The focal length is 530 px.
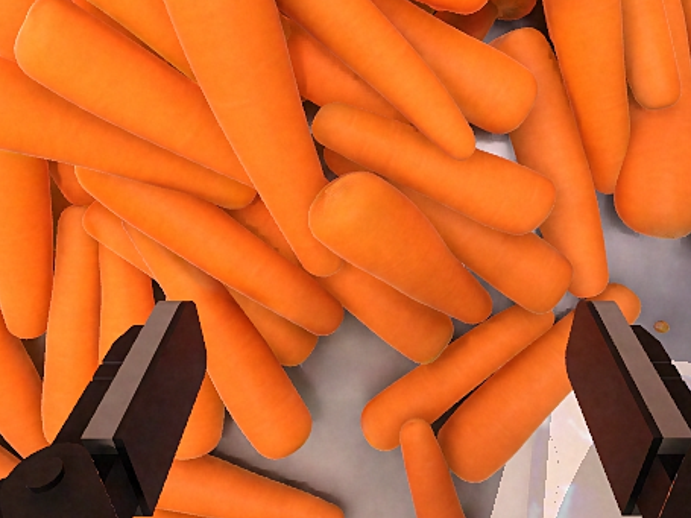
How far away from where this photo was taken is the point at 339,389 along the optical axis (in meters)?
0.395

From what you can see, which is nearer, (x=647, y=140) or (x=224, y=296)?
(x=647, y=140)

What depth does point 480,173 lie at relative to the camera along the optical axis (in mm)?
291

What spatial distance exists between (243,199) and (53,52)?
0.126 metres

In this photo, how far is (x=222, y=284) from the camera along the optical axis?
349 millimetres

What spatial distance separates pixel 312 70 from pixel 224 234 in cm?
10.8

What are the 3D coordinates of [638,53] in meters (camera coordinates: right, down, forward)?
(0.161, -0.113, 0.277)

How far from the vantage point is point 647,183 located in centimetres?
29.0

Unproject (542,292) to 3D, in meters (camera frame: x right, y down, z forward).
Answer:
(0.119, 0.020, 0.317)

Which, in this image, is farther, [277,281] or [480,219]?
[277,281]

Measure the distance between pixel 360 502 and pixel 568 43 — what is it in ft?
1.113

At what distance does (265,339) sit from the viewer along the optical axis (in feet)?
1.168

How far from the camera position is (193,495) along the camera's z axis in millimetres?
384

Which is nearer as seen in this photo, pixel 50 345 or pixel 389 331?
pixel 389 331

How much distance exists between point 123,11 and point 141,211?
109 millimetres

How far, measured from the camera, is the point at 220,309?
340 mm

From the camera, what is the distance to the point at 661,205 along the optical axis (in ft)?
0.940
